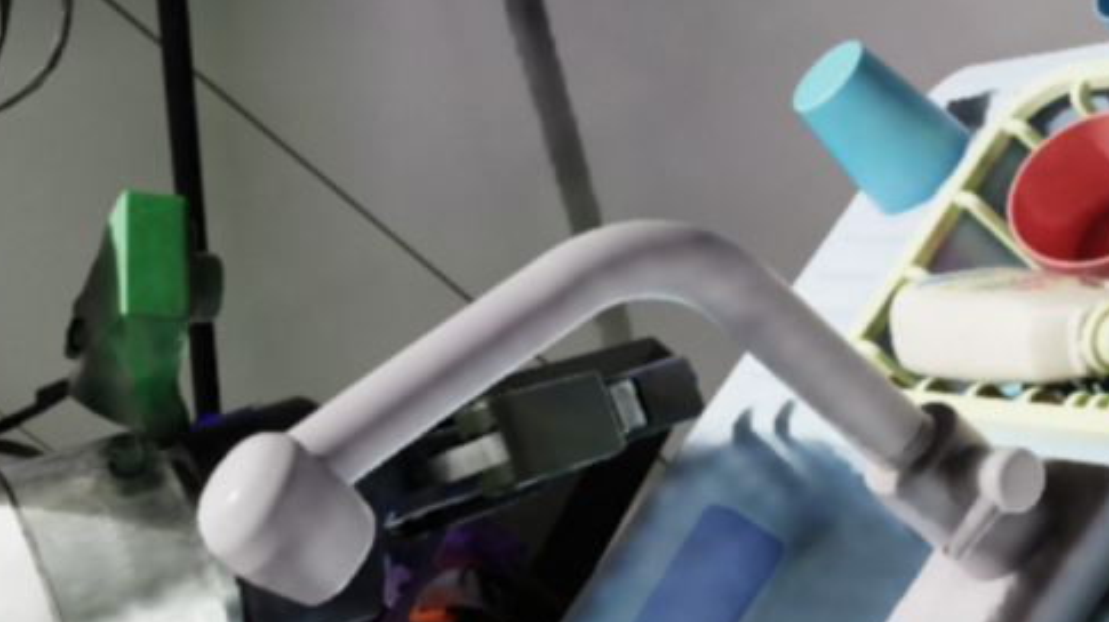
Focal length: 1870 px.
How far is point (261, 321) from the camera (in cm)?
239.9
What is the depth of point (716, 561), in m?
0.689
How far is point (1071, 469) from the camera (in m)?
0.483
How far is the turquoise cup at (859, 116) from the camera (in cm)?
66.3
